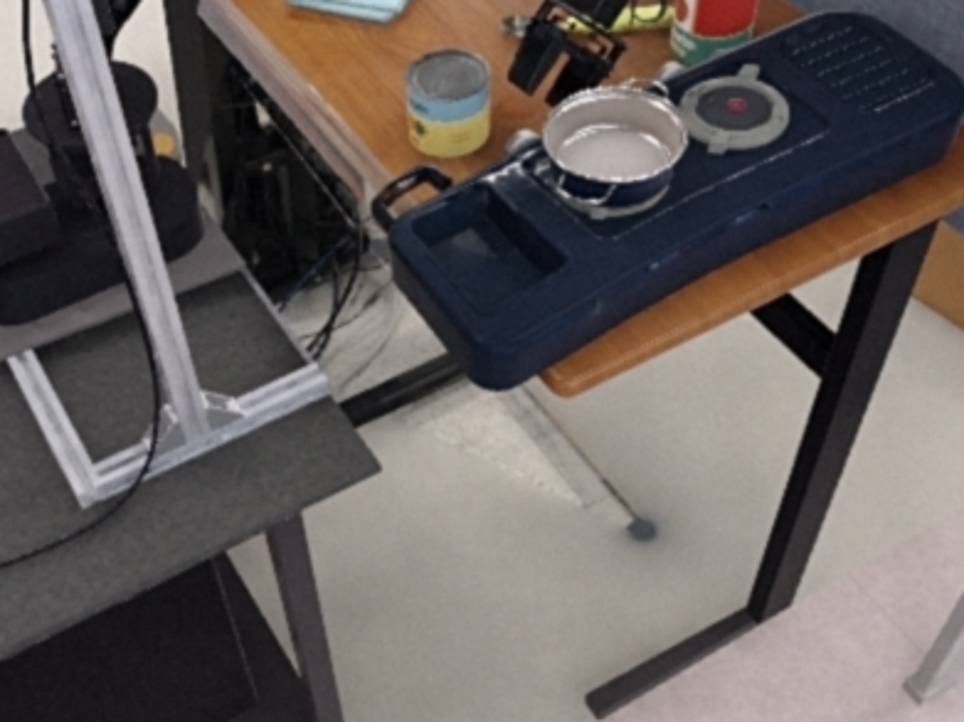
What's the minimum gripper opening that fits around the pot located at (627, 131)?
around 0.098 metres
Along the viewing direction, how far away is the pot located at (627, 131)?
around 0.915 metres
